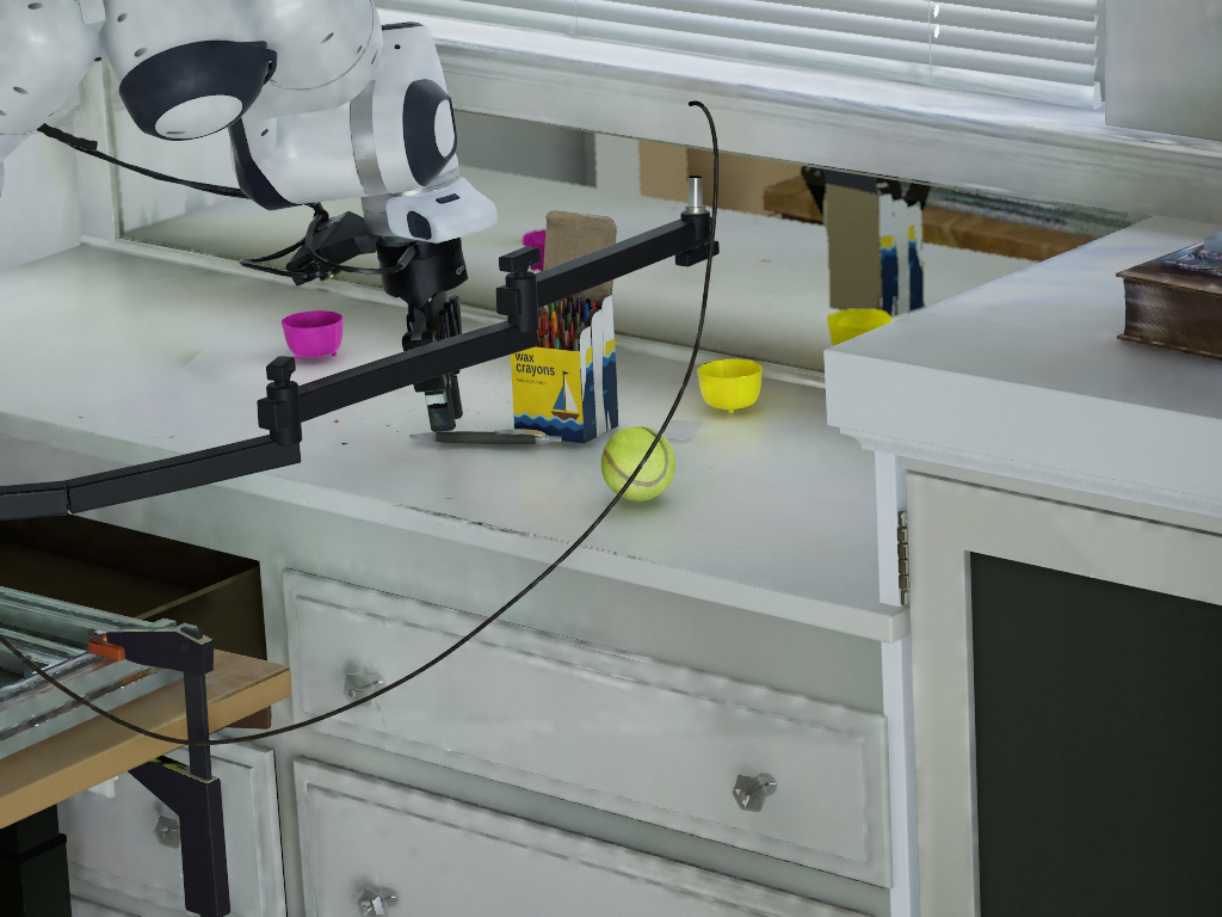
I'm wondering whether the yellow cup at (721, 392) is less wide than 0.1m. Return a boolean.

True

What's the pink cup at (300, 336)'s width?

0.05m.

